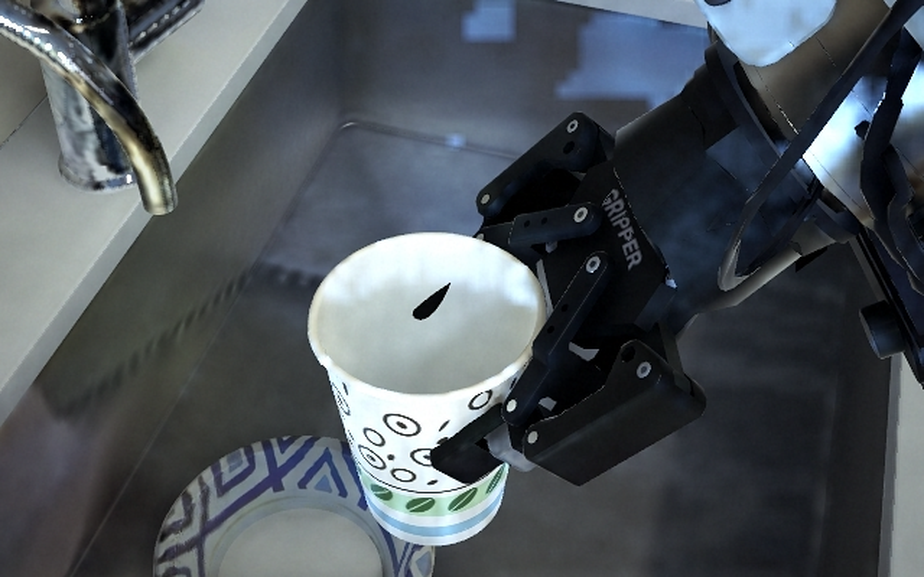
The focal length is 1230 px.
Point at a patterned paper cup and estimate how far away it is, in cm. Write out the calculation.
Pixel: (355, 318)
Endpoints: (376, 521), (447, 233)
Size in the image = √((447 − 376)² + (521 − 233)²) = 297 px
Real size ≈ 12.6 cm
Depth = focal length × real size / size in the image = 1230 × 12.6 / 297 = 52.2 cm
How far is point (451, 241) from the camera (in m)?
0.483
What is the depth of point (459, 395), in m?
0.428
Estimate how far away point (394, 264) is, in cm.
48.8
